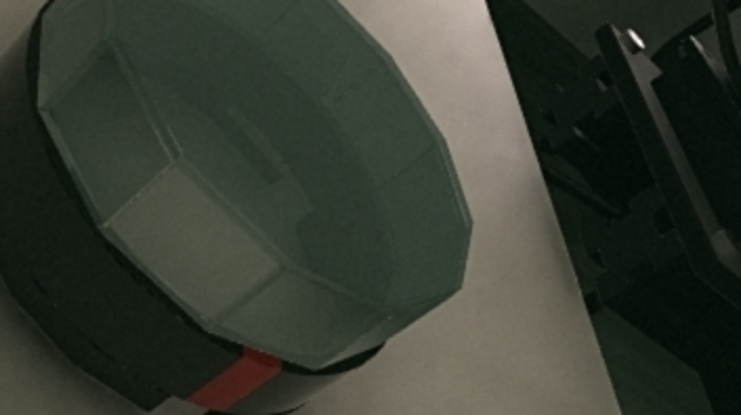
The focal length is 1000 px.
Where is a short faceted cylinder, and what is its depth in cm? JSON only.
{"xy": [141, 114], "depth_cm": 14.3}
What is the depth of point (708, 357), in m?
0.320
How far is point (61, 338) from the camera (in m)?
0.157
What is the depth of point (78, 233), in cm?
14.9
